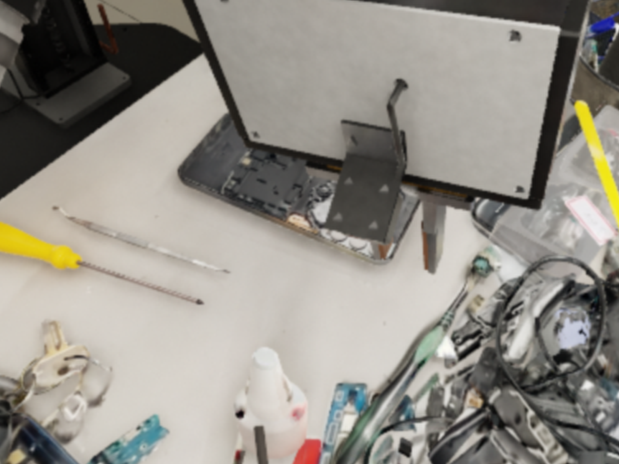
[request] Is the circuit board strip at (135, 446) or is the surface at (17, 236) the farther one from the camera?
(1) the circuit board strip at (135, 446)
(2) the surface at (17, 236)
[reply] 2
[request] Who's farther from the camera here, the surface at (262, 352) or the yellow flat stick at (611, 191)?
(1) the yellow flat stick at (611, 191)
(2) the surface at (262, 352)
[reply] 1
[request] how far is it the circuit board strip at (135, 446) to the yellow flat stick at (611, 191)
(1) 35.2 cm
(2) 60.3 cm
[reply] 1
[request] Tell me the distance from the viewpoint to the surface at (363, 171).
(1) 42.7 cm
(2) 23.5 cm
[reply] 2
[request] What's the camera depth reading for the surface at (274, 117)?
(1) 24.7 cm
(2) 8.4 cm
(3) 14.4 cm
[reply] 1
